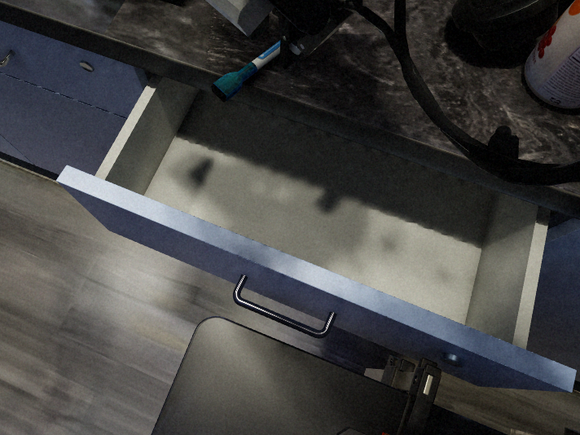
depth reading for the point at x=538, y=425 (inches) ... 45.8
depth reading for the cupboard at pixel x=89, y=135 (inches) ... 29.7
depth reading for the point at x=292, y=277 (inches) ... 15.8
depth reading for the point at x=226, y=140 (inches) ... 23.4
